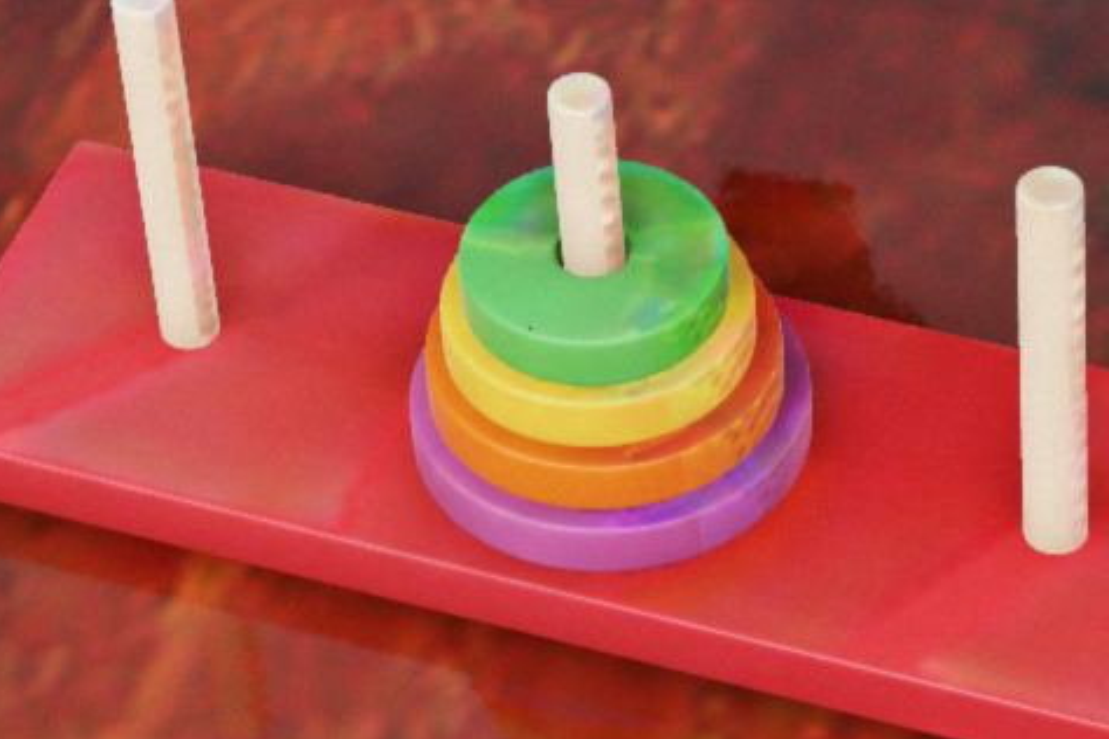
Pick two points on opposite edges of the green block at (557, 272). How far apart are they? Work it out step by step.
True size ≈ 3.4 cm
Endpoints: (458, 272), (729, 272)
Size in pixels = 729 - 458 = 271 px
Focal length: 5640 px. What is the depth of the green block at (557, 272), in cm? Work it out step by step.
Distance from the camera = focal length * true size / size in pixels = 5640 * 3.4 / 271 = 70.8 cm
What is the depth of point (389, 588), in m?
0.724
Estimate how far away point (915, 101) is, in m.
0.789
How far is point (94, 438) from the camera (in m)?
0.739
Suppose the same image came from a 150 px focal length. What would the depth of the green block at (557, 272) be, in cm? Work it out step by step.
Distance from the camera = focal length * true size / size in pixels = 150 * 3.4 / 271 = 1.9 cm
